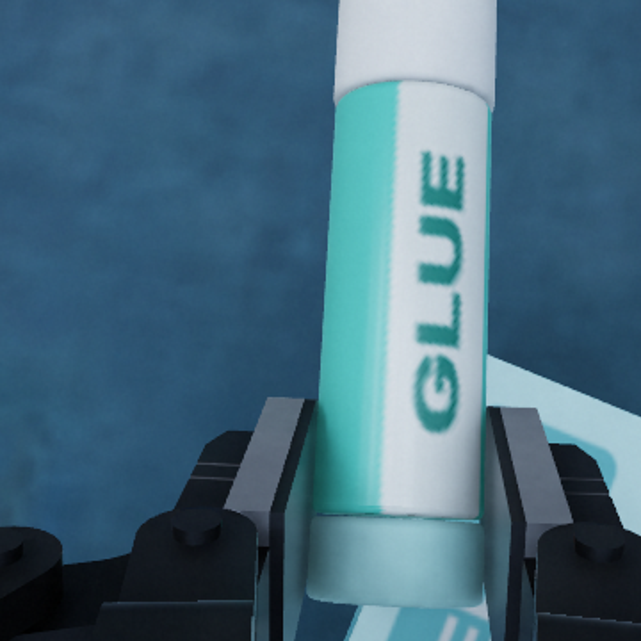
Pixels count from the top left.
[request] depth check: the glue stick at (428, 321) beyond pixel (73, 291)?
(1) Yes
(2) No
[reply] 2
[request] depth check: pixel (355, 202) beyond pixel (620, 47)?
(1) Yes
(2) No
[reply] 2
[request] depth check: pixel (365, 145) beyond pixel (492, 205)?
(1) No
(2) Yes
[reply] 1
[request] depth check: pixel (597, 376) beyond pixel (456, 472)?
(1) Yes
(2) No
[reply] 1
